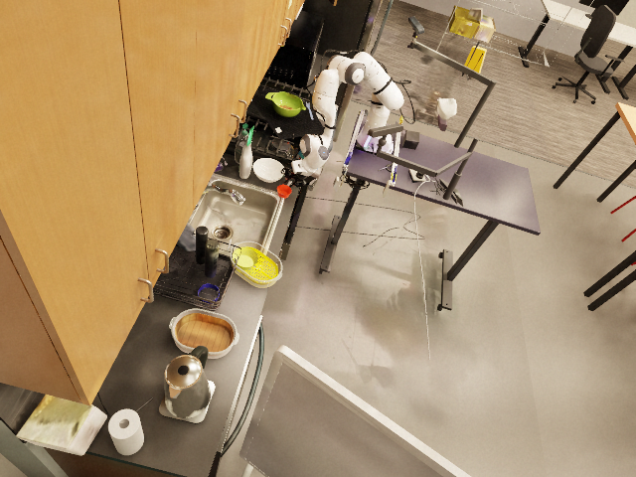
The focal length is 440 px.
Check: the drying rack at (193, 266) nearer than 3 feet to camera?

No

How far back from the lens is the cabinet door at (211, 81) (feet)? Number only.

4.3

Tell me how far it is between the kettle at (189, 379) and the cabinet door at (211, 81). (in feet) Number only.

3.1

